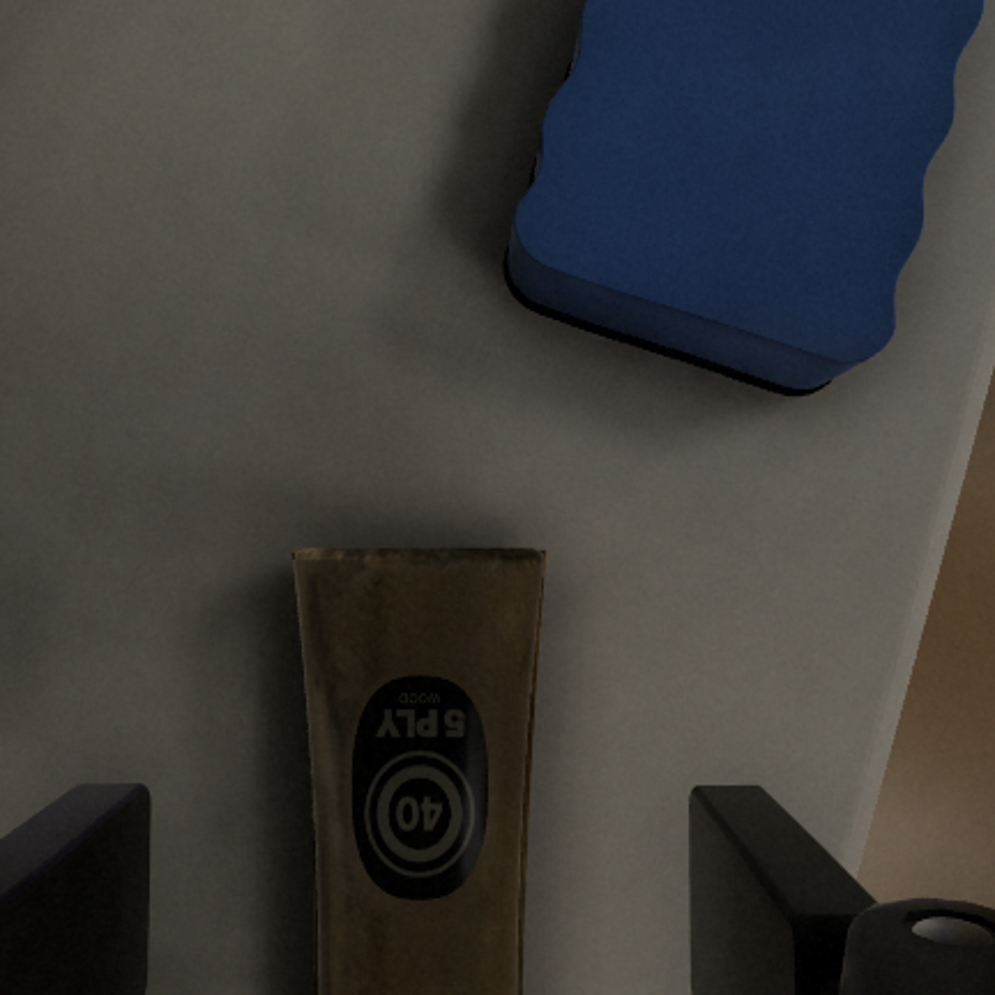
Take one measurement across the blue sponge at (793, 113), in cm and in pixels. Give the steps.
Actual size: about 5.0 cm
Opposite edges: (573, 51), (934, 153)
Size in the image = sqrt((934 - 573)^2 + (153 - 51)^2) = 375 px
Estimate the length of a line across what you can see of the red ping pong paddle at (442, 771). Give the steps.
Actual size: about 2.8 cm
Opposite edges: (311, 771), (532, 771)
Size in the image = 532 - 311 = 221 px
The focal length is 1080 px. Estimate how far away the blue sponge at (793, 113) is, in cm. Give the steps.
Depth = focal length * actual size / size in the image = 1080 * 5.0 / 375 = 14.4 cm
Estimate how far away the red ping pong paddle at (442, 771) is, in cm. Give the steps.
Depth = focal length * actual size / size in the image = 1080 * 2.8 / 221 = 13.7 cm
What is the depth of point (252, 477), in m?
0.157
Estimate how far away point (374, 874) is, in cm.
12.7
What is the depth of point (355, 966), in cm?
12.7
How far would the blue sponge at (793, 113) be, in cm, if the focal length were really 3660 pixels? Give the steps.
Depth = focal length * actual size / size in the image = 3660 * 5.0 / 375 = 48.8 cm
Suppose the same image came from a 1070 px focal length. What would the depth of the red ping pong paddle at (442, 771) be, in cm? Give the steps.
Depth = focal length * actual size / size in the image = 1070 * 2.8 / 221 = 13.6 cm
